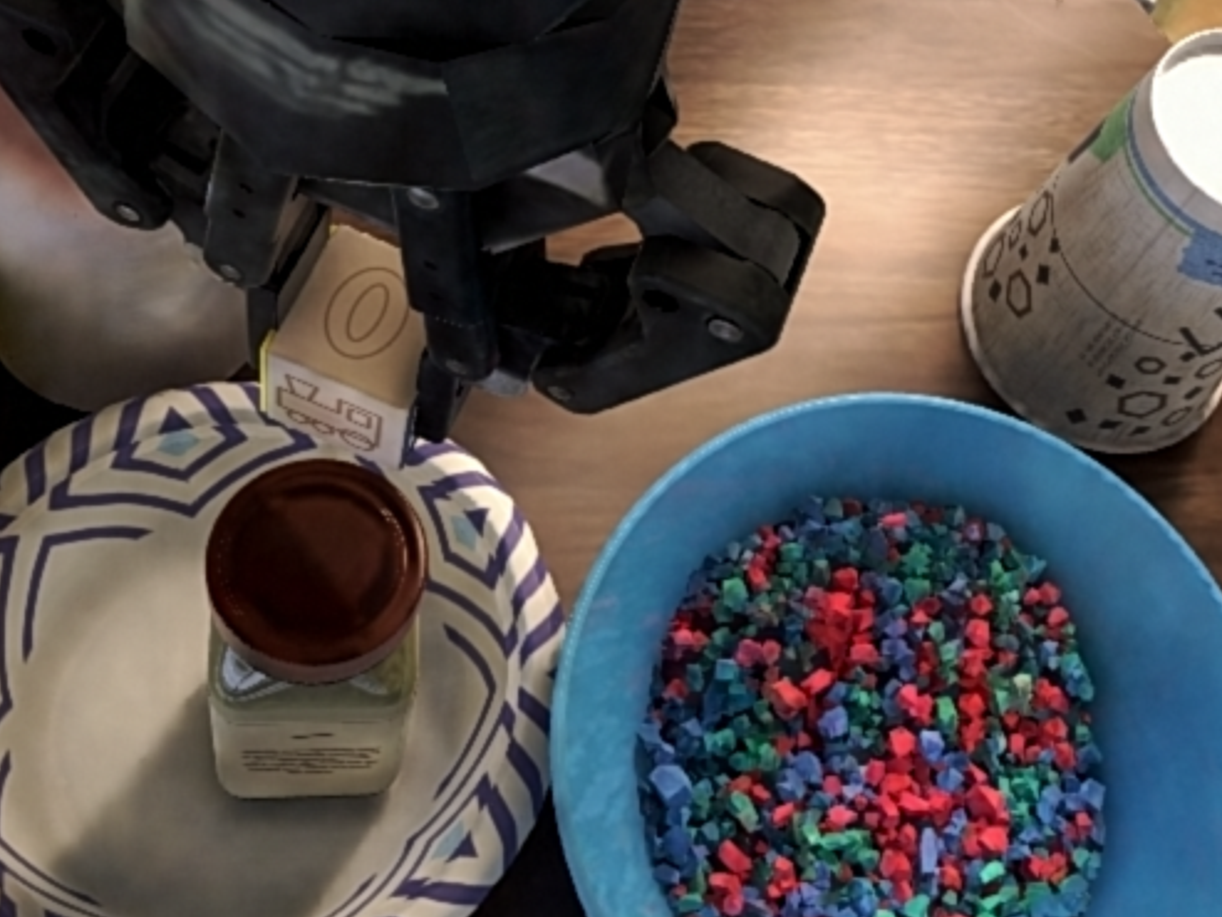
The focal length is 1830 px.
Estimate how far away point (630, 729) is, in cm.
45.0
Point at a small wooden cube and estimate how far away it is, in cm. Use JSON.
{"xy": [348, 320], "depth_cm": 33.3}
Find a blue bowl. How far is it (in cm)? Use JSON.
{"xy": [1148, 677], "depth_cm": 46.8}
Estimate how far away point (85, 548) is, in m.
0.449
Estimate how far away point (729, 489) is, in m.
0.455
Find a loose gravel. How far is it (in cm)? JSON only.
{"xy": [831, 635], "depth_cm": 46.4}
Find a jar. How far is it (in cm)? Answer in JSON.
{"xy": [301, 729], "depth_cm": 39.1}
